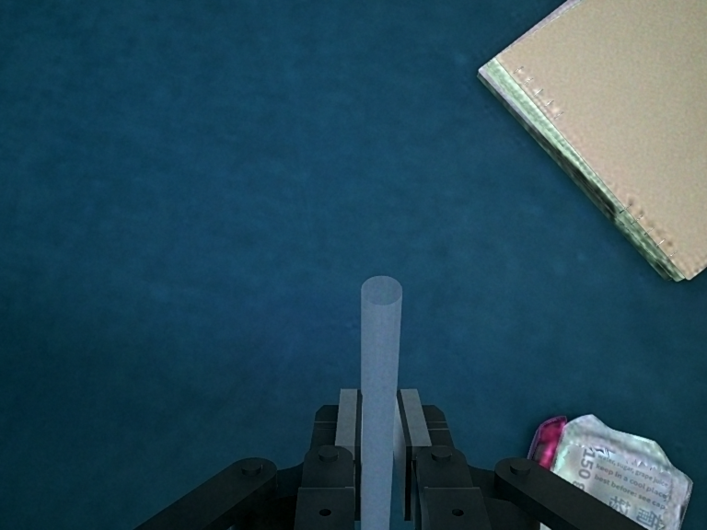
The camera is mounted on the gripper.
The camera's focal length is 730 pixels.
Along the approach vector, what's the offset from the TCP to the notebook at (547,145)?
Options: 6.8 in | 13.4 in
Answer: 13.4 in
Is the notebook at (547,145) on the left or right of the gripper as seen in the photo?
Options: right | left
Answer: right
What is the vertical displacement of the notebook at (547,145) from the gripper axis in the tool frame?
Options: down 1.8 in | up 1.8 in
Answer: up 1.8 in
